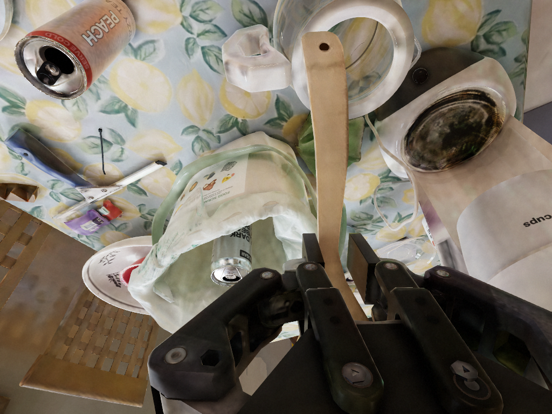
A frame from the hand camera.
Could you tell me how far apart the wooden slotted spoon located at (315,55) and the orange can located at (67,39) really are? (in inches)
8.5 inches.
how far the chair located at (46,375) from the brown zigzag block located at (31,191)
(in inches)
27.2 inches.
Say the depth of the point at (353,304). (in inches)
6.6 inches.
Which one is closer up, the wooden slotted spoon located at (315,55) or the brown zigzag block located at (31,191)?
The wooden slotted spoon.
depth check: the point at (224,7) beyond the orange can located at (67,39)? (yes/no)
Yes.
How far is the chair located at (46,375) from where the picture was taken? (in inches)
35.6 inches.
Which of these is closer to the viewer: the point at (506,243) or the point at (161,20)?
The point at (506,243).
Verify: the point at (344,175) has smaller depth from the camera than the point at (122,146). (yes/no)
Yes.
